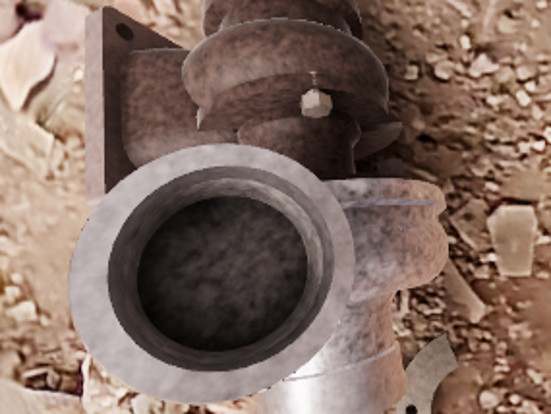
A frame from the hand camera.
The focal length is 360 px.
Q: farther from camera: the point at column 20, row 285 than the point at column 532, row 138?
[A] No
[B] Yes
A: B
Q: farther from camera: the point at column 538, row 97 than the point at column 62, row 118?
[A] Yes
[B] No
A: B
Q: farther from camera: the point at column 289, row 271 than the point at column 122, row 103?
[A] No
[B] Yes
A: A
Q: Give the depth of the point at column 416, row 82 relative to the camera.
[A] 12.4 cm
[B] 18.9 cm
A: B
